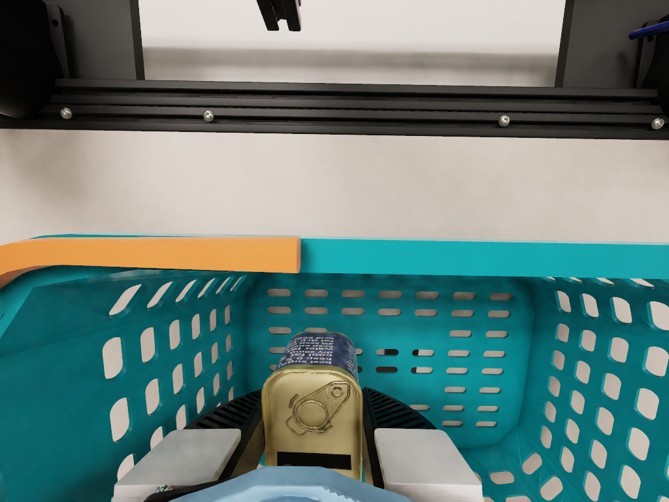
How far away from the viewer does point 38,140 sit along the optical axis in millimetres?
224

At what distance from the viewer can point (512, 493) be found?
0.23 metres

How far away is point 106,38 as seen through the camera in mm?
229

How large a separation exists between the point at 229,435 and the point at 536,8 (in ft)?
1.64

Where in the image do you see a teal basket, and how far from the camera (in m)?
[82,459], 0.111 m

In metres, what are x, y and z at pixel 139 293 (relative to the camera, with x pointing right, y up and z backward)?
(-0.092, -0.020, -0.124)

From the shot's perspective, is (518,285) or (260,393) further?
(518,285)

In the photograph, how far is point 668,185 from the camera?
22.9cm

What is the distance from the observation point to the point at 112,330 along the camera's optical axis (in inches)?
4.72

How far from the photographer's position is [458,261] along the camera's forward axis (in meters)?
0.08

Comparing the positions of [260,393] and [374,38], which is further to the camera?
[374,38]

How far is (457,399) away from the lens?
257 millimetres

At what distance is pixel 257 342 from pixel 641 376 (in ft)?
0.93

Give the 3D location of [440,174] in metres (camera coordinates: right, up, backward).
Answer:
(0.091, 0.066, -0.228)

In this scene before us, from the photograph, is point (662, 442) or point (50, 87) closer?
point (662, 442)

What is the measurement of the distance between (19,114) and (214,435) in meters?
0.30

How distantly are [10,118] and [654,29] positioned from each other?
525mm

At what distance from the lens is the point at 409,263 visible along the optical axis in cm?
7.6
